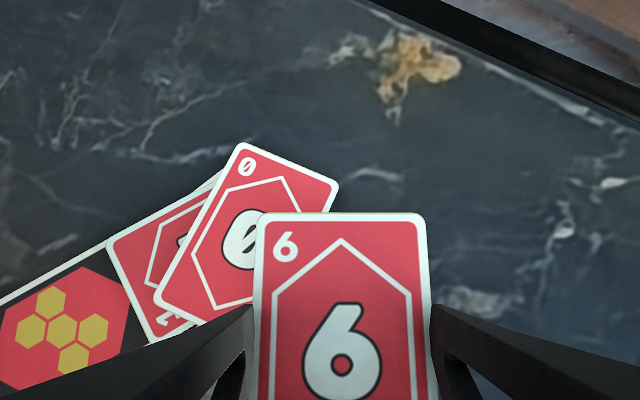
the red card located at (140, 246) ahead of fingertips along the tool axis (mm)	65
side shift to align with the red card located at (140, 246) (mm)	91 to the left
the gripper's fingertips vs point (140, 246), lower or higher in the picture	lower
